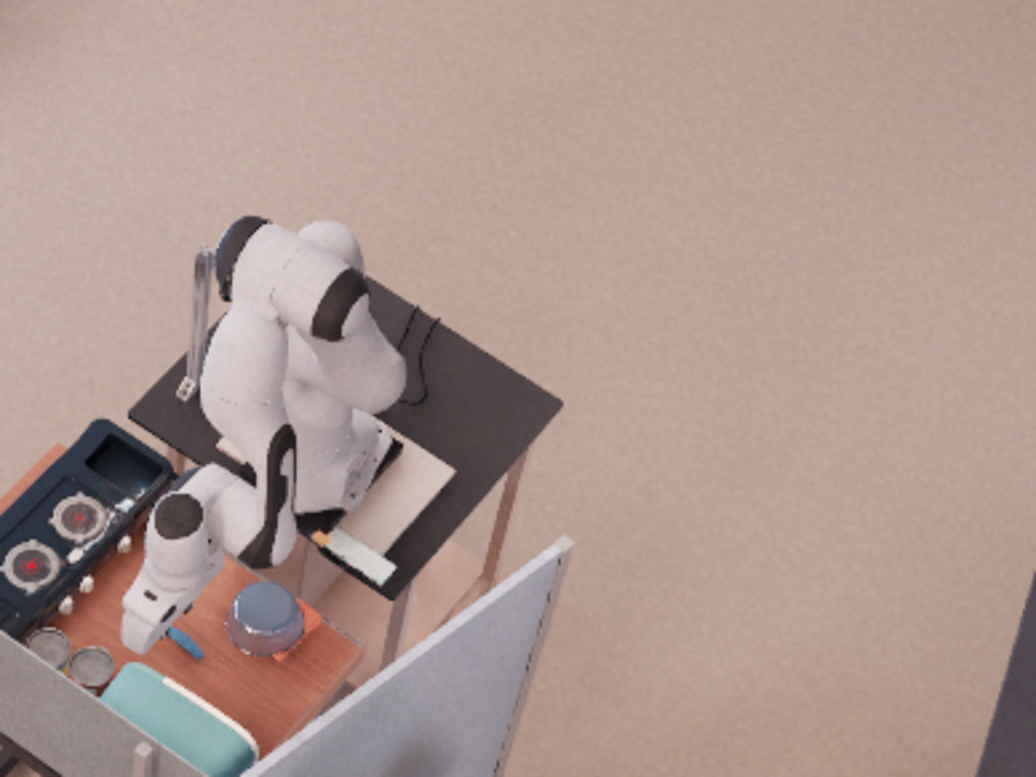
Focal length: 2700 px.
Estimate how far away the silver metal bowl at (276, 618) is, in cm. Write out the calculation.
Actual span ≈ 11.5 cm
Edge pixels: (226, 619), (304, 619)
Span in pixels = 304 - 226 = 78 px
Depth = focal length * actual span / span in pixels = 2700 * 11.5 / 78 = 398.1 cm
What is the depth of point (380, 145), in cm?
554.0
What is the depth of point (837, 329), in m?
5.441
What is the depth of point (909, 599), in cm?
512.6
